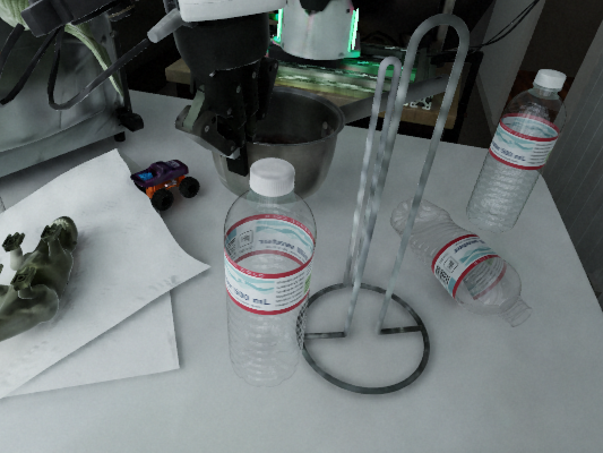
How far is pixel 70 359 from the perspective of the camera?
363 millimetres

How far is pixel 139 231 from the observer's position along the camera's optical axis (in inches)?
18.08

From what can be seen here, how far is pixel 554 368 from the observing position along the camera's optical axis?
15.66 inches

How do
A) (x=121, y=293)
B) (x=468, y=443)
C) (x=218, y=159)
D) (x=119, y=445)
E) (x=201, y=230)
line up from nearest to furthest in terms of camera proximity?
(x=119, y=445) < (x=468, y=443) < (x=121, y=293) < (x=218, y=159) < (x=201, y=230)

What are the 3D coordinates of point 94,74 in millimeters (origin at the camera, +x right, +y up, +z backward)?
(-270, 199, -559)

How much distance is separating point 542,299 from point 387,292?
20.8cm

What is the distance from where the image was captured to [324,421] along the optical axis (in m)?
0.34

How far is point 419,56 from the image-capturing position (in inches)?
37.49

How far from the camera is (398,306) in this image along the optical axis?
0.44 metres

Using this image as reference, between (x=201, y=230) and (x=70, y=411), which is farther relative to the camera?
(x=201, y=230)

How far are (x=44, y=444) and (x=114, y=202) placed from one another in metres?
0.27

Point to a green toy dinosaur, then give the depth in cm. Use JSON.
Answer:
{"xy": [36, 275], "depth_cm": 37.2}

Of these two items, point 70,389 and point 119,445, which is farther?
point 70,389

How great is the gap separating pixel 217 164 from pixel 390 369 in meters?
0.27

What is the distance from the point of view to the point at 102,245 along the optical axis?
0.45 metres

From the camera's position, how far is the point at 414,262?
497 millimetres

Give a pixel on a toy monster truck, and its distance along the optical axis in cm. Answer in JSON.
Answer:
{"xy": [158, 173], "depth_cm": 51.9}

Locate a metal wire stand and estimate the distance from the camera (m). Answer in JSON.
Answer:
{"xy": [388, 144], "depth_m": 0.279}

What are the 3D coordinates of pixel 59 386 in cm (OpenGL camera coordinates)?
(-19.4, -12.8, -34.3)

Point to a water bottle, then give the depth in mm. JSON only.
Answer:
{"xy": [266, 309], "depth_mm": 292}

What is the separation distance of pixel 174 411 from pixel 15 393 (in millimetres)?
126
